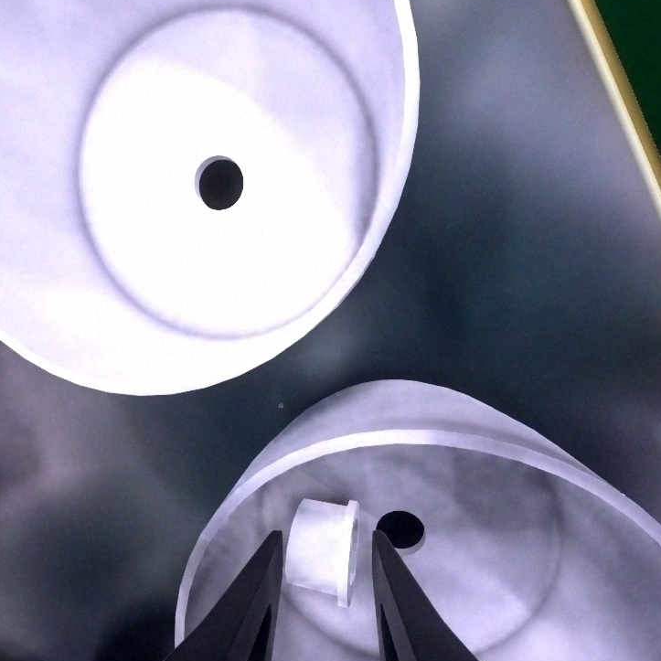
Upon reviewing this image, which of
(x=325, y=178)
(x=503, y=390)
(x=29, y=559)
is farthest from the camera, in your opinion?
(x=29, y=559)

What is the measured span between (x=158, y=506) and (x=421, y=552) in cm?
11.3

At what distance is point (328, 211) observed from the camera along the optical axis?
0.080 m

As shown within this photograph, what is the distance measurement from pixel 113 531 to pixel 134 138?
0.546 ft

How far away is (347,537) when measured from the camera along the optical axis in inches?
2.84

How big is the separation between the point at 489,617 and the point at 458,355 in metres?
0.086

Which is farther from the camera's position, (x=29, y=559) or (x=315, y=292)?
(x=29, y=559)

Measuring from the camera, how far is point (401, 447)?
0.283 ft

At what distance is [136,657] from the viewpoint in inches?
5.40

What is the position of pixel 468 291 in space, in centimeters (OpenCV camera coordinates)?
(5.0, -1.4, 9.6)

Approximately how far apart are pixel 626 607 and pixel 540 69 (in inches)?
6.05

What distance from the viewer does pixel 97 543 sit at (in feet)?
0.431

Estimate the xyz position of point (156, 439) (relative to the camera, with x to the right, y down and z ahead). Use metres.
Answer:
(-0.076, 0.048, 0.120)

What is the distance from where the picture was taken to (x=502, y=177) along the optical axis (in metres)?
0.090

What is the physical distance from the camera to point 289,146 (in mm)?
79

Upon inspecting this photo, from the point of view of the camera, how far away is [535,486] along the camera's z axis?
0.271 ft

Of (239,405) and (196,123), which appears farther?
(239,405)
